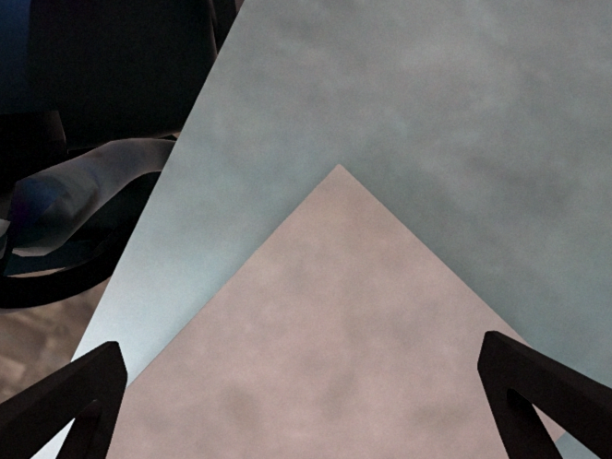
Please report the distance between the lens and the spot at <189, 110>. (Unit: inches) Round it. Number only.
21
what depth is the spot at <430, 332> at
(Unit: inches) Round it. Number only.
7
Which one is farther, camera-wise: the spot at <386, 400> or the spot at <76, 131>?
spot at <76, 131>
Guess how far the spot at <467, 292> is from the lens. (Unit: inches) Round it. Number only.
7
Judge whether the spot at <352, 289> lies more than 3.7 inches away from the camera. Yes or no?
Yes.
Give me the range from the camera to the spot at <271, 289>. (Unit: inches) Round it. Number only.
7
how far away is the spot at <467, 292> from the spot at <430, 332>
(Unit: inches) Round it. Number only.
1
